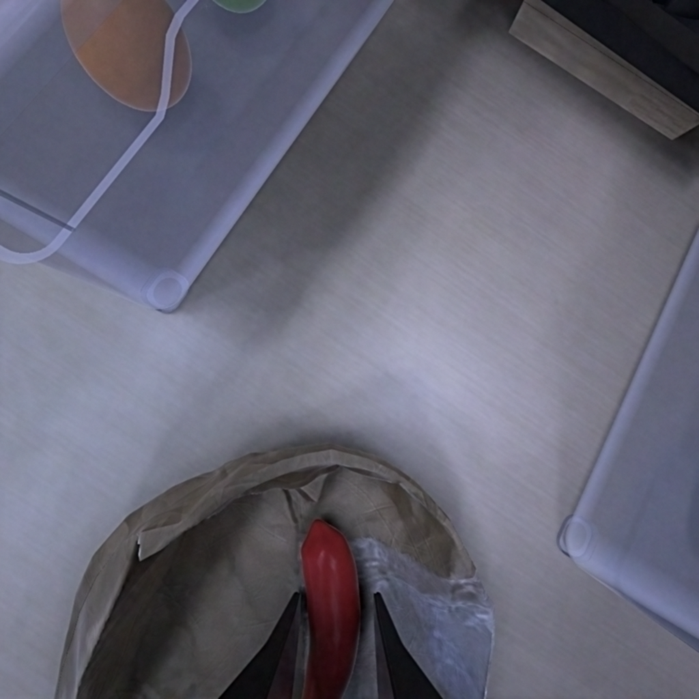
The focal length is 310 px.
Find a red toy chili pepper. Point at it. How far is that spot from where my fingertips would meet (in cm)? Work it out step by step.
Where the fingertips would meet: at (337, 607), depth ~ 12.9 cm
Red toy chili pepper: at (334, 596), depth ~ 11.7 cm
Forward = object depth - fingertip depth = 11.7 - 12.9 = -1.2 cm
Right of the fingertips ~ -0.1 cm
Down from the fingertips ~ -1.5 cm
Distance = sqrt(forward**2 + right**2 + down**2) = sqrt((-1.2)**2 + (-0.1)**2 + (-1.5)**2) = 1.9 cm
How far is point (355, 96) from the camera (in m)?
0.168
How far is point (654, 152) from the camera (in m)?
0.183
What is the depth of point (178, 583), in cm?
12.6
